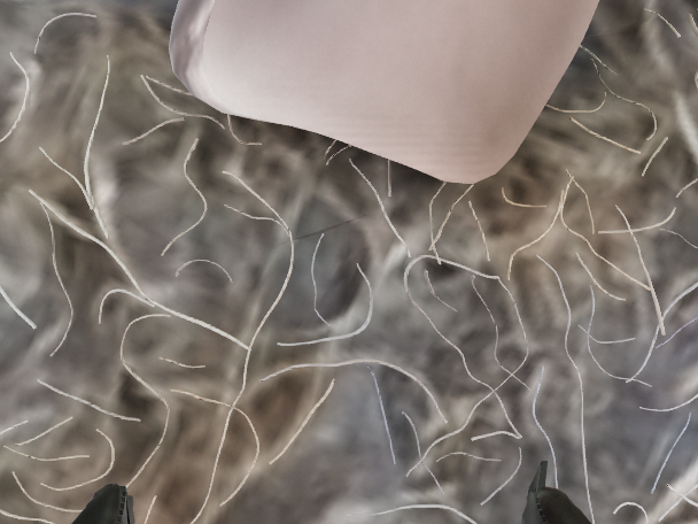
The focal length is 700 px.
fingertip-to-pixel (x=366, y=174) distance ... 15.2 centimetres
L/R offset from the jaws to pixel (x=160, y=266) ... left by 5.7 centimetres
pixel (x=418, y=479) left/right of gripper ... right
fingertips to pixel (x=418, y=479) along approach axis ... 10.9 centimetres
